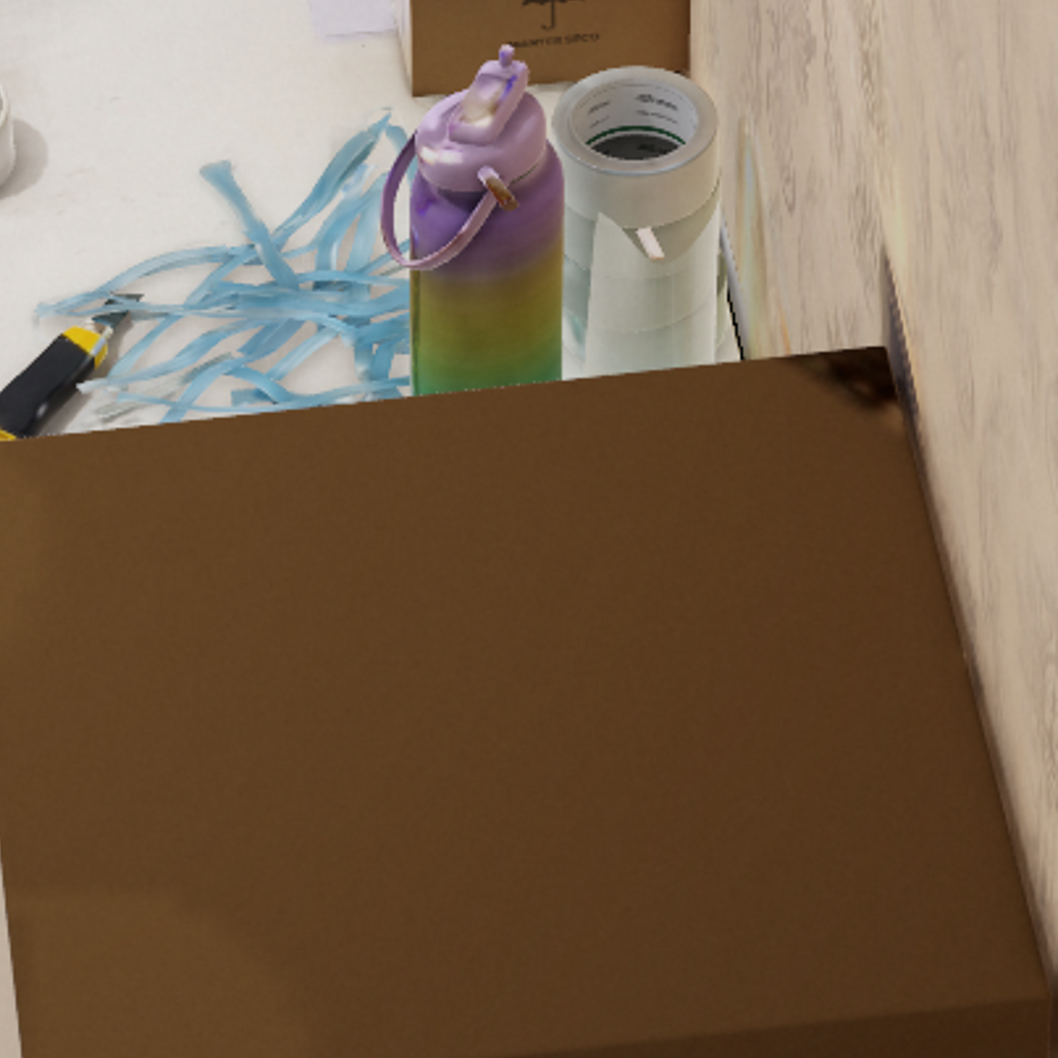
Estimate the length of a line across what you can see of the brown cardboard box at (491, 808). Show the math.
Real size ≈ 52.0 cm
Edge pixels: (0, 862), (989, 754)
Size in the image = sqrt((989 - 0)^2 + (862 - 754)^2) = 995 px
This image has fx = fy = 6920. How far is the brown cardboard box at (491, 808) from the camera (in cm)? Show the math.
Depth = focal length * real size / size in the image = 6920 * 52.0 / 995 = 361.6 cm
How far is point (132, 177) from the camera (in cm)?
463.0
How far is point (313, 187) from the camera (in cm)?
460.6
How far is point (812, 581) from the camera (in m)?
3.714
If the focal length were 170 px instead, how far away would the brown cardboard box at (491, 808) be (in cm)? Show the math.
Depth = focal length * real size / size in the image = 170 * 52.0 / 995 = 8.9 cm
